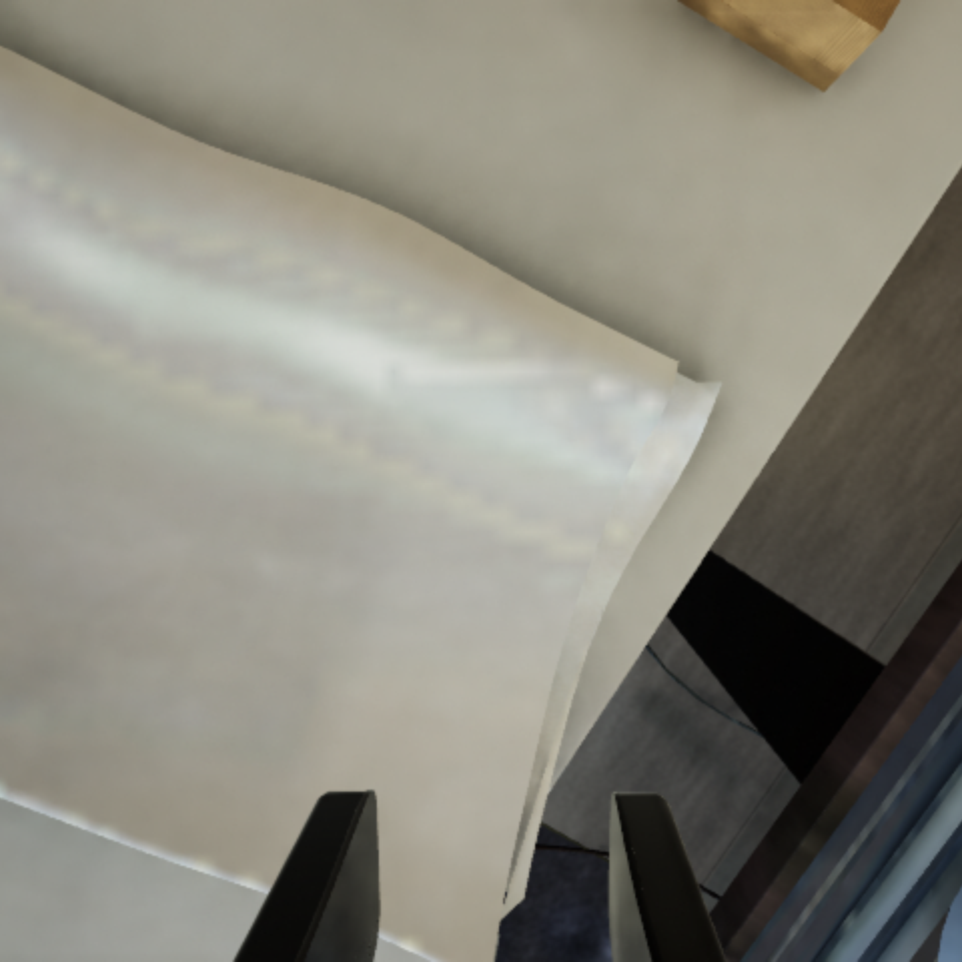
jaw tip to the wooden tray seen at (774, 43) distance - 0.186 meters
fingertip-to-spot at pixel (802, 295) distance - 0.152 meters
Wrist camera up/down from the gripper axis toward the spot at pixel (301, 181) - up
